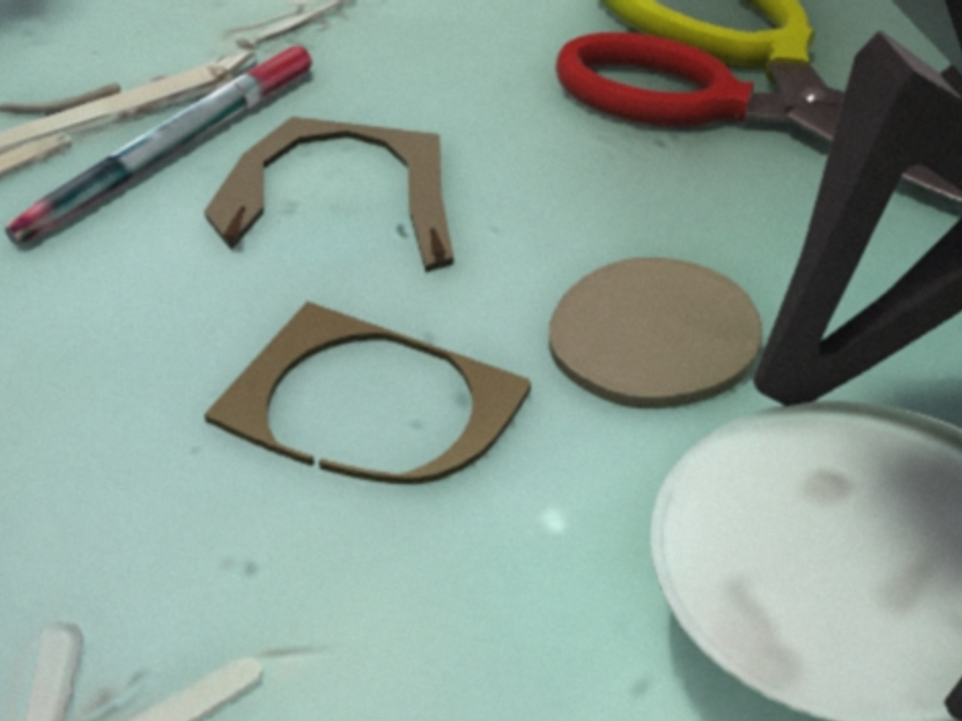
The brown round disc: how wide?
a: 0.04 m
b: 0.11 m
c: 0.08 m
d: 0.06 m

d

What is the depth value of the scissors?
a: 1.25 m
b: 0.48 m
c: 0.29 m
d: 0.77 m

b

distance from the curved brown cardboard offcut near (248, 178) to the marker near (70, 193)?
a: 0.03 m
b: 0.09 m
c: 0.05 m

c

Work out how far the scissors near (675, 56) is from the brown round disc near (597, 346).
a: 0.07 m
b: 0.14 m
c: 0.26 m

b

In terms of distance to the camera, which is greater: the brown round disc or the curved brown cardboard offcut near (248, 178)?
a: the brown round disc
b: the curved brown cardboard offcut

b

